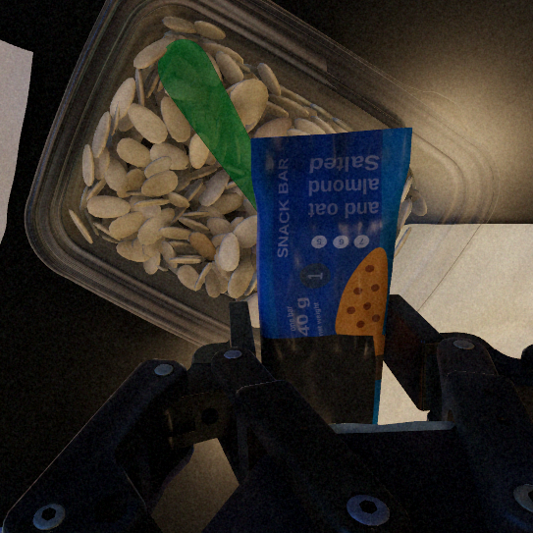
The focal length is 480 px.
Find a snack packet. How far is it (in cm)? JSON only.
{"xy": [323, 182], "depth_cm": 14.1}
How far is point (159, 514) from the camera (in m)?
0.371
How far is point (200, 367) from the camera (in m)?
0.132
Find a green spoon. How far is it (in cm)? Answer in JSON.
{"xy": [190, 92], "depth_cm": 20.9}
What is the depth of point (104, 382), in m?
0.326
